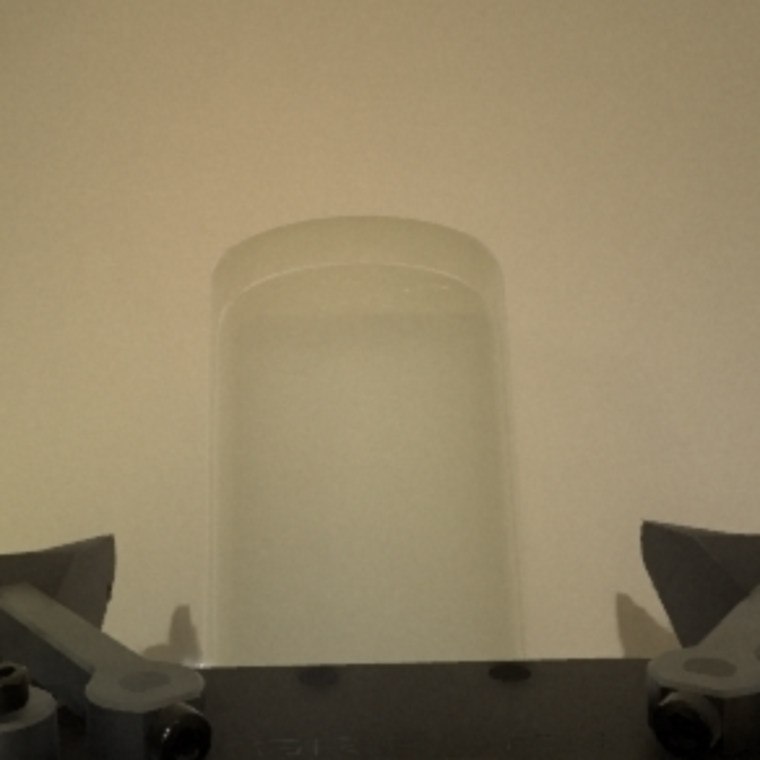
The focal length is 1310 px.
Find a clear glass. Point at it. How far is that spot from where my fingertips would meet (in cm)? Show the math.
Where the fingertips would meet: at (371, 533), depth: about 23.2 cm
Clear glass: at (321, 433), depth: about 23.5 cm
Forward = object depth - fingertip depth = 23.5 - 23.2 = 0.3 cm
Right of the fingertips: about -0.9 cm
Down from the fingertips: about -1.8 cm
Straight-line distance = sqrt(forward^2 + right^2 + down^2) = sqrt(0.3^2 + (-0.9)^2 + (-1.8)^2) = 2.0 cm
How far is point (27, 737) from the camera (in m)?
0.113
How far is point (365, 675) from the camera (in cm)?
13.7
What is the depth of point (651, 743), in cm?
11.9
